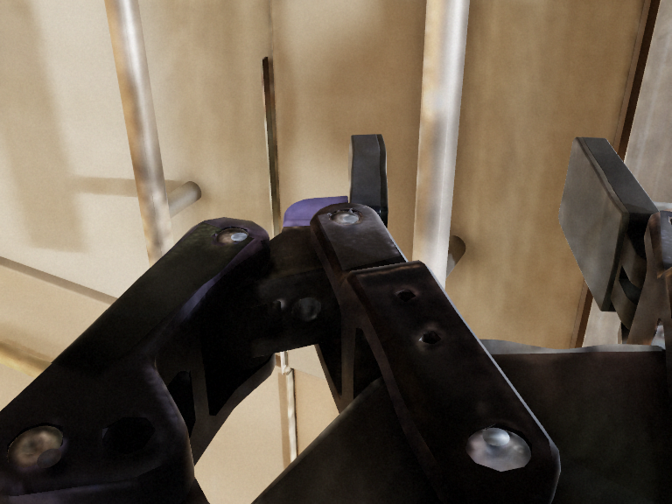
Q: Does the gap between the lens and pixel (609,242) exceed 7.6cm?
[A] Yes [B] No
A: [A] Yes
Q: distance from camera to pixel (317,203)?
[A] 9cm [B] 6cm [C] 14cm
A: [C] 14cm
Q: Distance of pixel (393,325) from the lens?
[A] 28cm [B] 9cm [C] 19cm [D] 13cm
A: [B] 9cm
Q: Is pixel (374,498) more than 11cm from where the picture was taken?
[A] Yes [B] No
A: [B] No
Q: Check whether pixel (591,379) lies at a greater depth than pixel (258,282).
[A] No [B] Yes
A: [A] No
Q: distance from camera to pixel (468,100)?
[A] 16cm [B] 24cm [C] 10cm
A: [B] 24cm
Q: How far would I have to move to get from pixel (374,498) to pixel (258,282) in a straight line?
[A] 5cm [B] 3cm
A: [A] 5cm
